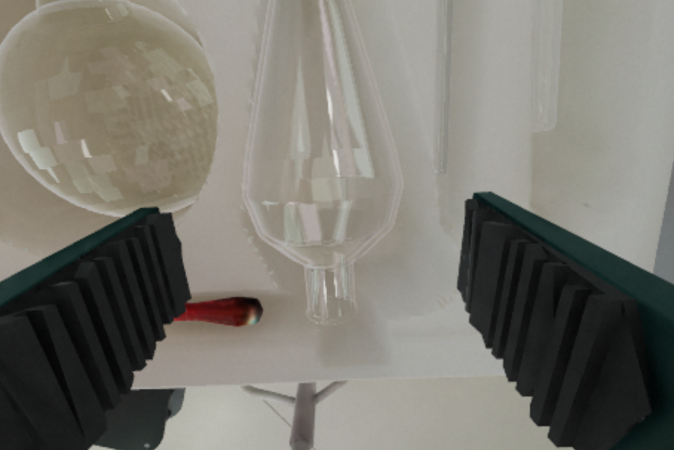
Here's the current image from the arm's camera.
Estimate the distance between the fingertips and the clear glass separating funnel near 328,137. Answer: 0.033 m
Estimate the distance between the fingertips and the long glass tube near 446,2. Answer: 0.083 m
